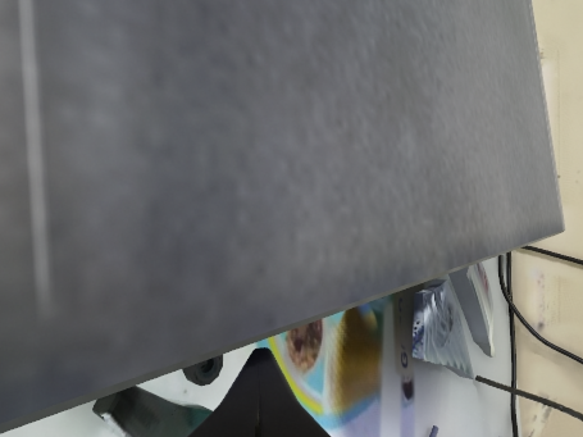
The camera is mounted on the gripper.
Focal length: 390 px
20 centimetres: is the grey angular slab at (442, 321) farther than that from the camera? yes
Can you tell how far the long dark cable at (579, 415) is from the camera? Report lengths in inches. 12.9 inches
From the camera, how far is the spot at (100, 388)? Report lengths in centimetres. 6.0 centimetres
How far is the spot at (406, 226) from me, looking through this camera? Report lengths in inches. 5.2 inches
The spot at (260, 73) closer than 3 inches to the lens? no
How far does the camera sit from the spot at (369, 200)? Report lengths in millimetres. 118 millimetres
